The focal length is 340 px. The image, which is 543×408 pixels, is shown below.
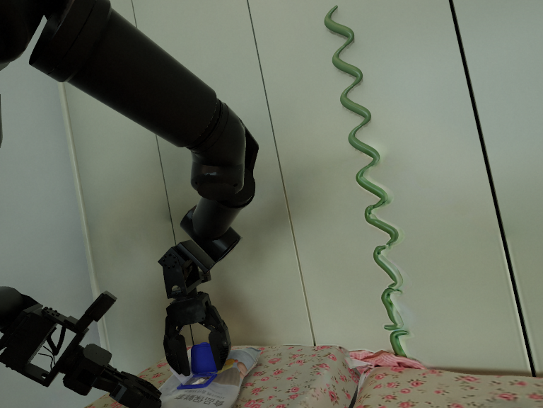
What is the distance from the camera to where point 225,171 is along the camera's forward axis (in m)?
0.460

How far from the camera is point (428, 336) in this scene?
0.747 meters

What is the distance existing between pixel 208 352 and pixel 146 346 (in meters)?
0.493

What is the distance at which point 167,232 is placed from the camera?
1093 mm

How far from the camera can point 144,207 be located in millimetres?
1135

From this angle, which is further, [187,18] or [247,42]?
[187,18]

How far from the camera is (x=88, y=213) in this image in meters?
1.268

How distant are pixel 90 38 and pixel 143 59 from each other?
1.92 inches

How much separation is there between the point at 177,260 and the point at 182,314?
4.66 inches

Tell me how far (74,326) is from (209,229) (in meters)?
0.286

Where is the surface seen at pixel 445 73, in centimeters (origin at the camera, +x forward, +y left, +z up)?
(70.4, -35.6, 26.8)

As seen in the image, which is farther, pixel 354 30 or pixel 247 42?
pixel 247 42

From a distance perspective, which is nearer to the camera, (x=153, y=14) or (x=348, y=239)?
(x=348, y=239)

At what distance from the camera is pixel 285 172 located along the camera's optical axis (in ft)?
2.917

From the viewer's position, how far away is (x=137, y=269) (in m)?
1.165

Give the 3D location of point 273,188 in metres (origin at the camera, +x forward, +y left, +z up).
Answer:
(0.911, -0.007, 0.040)

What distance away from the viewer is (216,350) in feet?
2.368

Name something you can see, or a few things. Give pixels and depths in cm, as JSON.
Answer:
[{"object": "pink checked cloth", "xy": [365, 355], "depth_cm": 80.3}]
